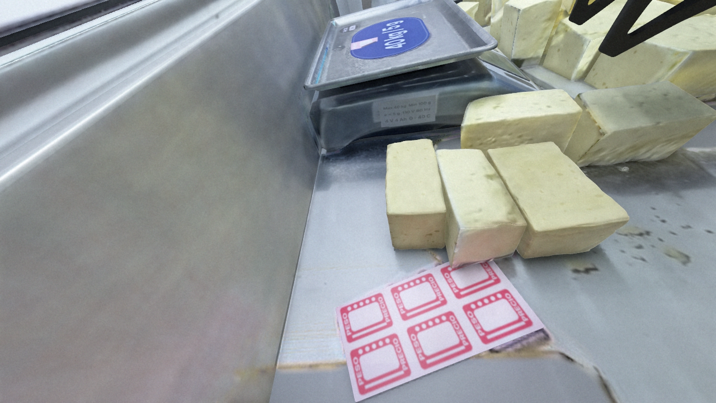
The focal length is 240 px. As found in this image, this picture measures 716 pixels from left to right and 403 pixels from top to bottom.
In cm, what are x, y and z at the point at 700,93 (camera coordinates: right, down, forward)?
(43.2, -13.6, 29.9)

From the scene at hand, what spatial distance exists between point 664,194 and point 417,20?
42.6 cm

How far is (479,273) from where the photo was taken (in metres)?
0.233

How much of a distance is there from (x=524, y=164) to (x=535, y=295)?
0.404ft

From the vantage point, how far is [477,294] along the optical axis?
221 mm

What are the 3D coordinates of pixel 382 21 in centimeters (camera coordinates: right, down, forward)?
(4.9, -36.1, 47.6)

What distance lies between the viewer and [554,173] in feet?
0.729

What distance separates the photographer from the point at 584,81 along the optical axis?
14.66 inches

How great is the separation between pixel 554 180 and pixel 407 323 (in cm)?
18.8

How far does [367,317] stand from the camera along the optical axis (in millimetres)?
230

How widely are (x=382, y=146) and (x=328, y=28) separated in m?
0.302

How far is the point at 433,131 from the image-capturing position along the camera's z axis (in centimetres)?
39.6

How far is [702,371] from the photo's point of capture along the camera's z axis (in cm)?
16.2

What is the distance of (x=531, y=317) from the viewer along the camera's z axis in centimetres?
20.1

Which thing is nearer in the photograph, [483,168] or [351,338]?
[351,338]

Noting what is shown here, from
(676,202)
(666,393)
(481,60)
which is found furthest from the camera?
(481,60)

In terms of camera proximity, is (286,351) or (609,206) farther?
(286,351)
